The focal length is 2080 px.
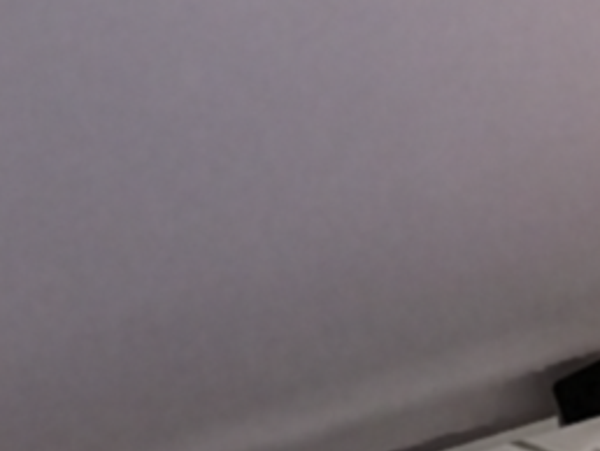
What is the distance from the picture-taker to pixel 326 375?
1.118 feet

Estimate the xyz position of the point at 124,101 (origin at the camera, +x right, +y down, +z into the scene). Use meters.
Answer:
(-0.025, -0.018, 0.301)

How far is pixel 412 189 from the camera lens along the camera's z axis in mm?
321

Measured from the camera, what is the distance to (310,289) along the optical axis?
1.080 ft

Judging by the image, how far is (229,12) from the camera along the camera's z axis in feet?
0.969

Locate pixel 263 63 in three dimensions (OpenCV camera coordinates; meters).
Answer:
(-0.005, -0.024, 0.302)

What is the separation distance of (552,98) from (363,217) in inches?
1.36

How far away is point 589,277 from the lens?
340mm

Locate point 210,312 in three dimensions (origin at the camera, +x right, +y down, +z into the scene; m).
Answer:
(-0.014, 0.014, 0.328)

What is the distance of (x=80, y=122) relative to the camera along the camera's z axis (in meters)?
0.302

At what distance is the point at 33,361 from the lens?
327 mm

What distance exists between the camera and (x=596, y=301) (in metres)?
0.343

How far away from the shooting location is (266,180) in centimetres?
31.5

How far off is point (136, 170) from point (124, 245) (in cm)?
1.4
